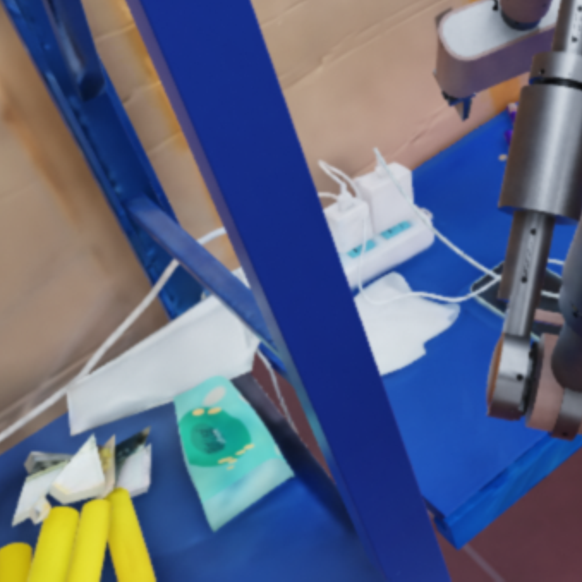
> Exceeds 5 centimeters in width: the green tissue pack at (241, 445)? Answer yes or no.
yes
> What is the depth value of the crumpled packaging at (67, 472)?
91.1 centimeters
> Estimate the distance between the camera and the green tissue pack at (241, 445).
92.6 centimeters
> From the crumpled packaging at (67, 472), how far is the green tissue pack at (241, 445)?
15.1 centimeters
